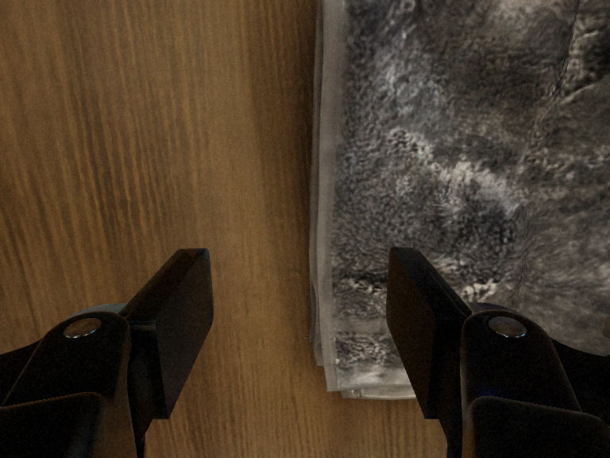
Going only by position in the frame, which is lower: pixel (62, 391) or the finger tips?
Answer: In the frame, pixel (62, 391) appears lower than the finger tips.
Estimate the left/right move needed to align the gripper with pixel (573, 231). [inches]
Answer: 4.0 inches to the right or so.
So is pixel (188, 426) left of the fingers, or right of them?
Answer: Confirmed: left.
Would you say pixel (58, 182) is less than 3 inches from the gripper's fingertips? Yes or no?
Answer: No.
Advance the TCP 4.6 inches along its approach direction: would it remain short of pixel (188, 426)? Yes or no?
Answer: No.
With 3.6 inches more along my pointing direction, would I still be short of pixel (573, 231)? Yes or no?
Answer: No.
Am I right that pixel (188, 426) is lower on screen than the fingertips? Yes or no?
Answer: Yes.
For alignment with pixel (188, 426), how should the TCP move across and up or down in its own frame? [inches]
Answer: Move 2.4 inches to the left and 4.7 inches down.
